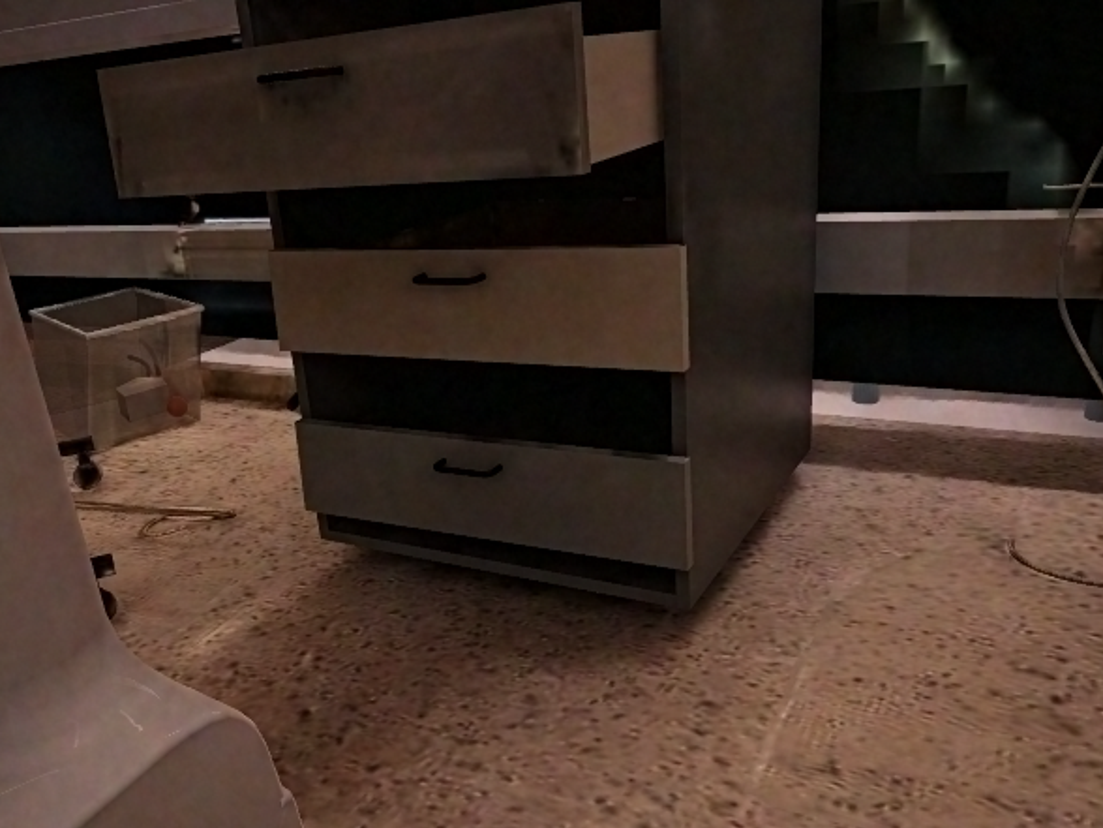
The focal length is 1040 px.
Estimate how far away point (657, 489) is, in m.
1.239
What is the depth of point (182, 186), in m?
1.161
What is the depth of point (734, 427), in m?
1.372
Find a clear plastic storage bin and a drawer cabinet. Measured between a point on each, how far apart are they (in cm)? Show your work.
Clear plastic storage bin: pixel (137, 387), depth ~ 225.8 cm
Drawer cabinet: pixel (357, 100), depth ~ 100.1 cm
Difference in the image plane ~ 61.7 cm
Depth difference = 225.8 - 100.1 = 125.7 cm
Distance = sqrt(difference in the image plane**2 + depth difference**2) = sqrt(61.7**2 + 125.7**2) = 140.0 cm
